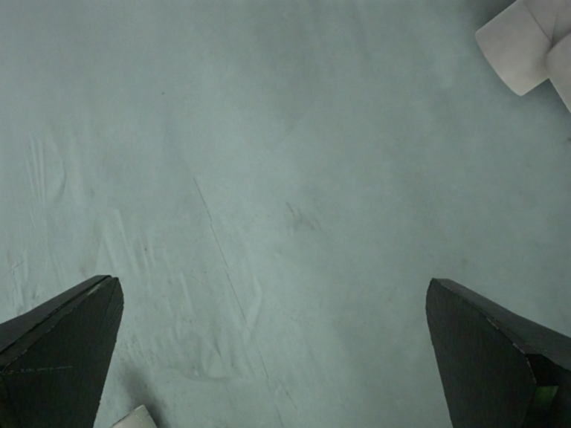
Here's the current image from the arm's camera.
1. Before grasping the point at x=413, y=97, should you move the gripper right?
Yes.
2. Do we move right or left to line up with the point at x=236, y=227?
Left.
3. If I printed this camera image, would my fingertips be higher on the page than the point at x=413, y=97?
No.
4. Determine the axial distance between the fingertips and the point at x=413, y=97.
0.129 m.
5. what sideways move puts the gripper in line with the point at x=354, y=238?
Right 0.042 m.
